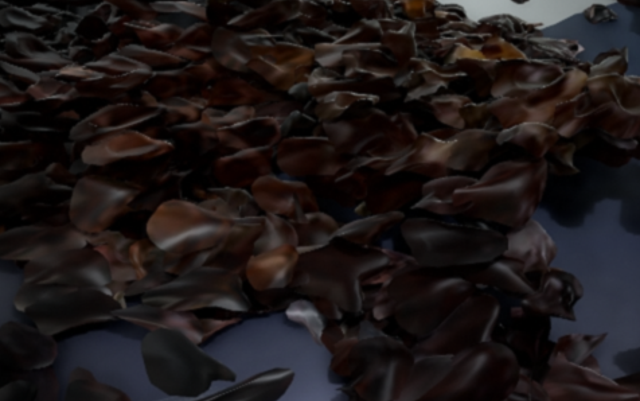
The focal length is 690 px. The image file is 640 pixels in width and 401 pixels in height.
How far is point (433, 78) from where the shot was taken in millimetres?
654

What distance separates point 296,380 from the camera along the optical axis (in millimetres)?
547

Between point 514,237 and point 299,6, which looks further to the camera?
point 299,6

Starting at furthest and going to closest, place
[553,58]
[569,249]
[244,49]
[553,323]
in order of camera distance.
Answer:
1. [553,58]
2. [244,49]
3. [569,249]
4. [553,323]

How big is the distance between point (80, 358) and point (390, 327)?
0.252 meters

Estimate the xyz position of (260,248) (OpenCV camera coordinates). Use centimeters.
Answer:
(-5.1, 4.1, 59.2)

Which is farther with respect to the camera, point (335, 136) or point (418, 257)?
point (335, 136)

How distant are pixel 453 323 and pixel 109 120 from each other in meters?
0.374

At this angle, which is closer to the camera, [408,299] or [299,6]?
[408,299]

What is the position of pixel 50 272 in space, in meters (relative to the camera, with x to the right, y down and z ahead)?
(-0.227, 0.061, 0.597)

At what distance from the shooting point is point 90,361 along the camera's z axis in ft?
1.849

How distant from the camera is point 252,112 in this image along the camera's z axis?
0.742m

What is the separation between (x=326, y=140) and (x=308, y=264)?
0.407 feet

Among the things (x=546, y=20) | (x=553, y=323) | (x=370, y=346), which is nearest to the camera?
(x=370, y=346)

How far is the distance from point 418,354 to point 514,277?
96 millimetres

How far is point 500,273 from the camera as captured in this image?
21.14 inches

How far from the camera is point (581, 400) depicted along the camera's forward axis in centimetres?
51.1

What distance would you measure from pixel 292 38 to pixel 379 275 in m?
0.319

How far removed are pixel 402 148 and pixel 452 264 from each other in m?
0.145

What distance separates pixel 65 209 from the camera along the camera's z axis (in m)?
0.632

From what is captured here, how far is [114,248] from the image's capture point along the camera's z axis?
622 mm

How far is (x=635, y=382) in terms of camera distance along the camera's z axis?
1.678 feet

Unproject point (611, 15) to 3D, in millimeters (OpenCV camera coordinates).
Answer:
(378, -240, 886)
